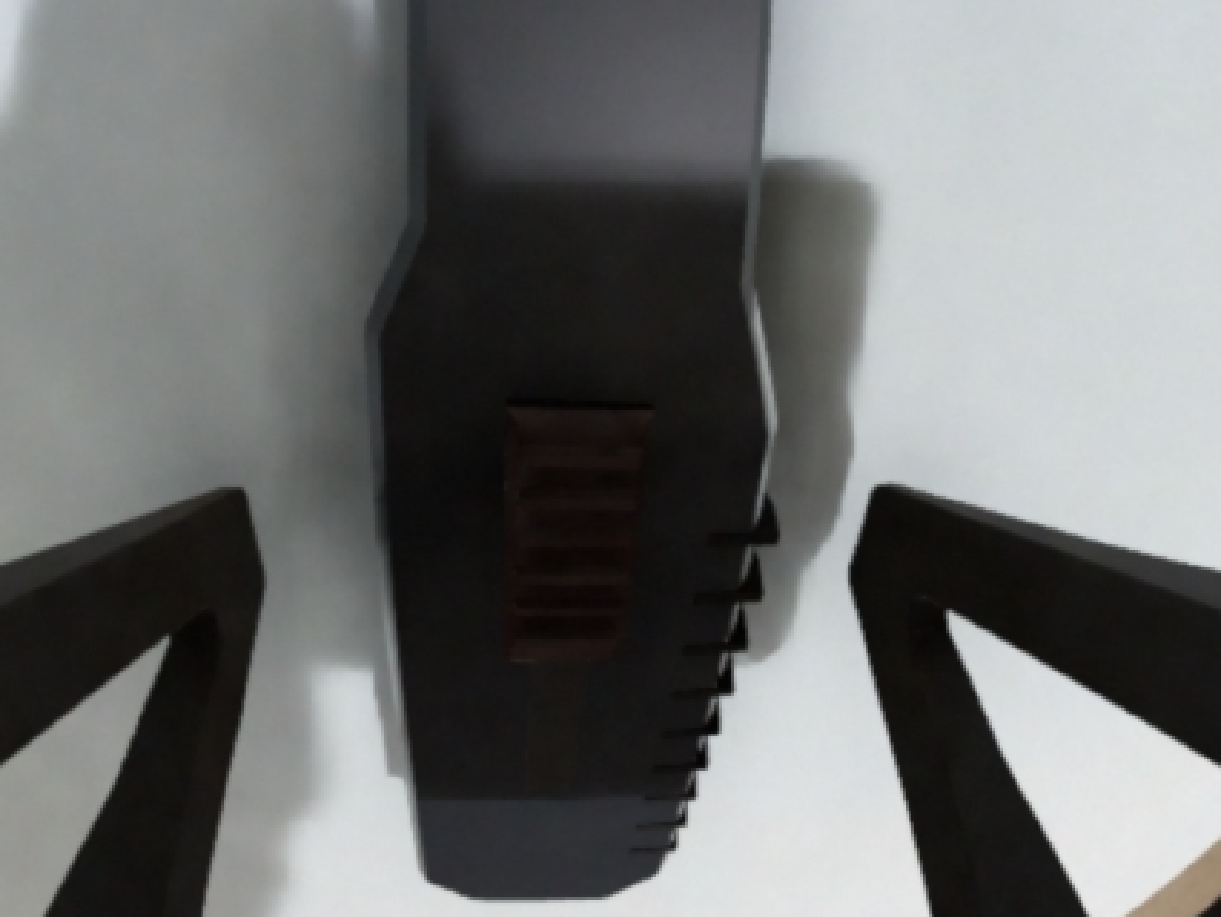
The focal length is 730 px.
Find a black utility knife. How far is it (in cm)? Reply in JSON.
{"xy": [589, 196], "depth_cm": 5.3}
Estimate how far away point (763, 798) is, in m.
0.118
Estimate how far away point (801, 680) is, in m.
0.103
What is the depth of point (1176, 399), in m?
0.081
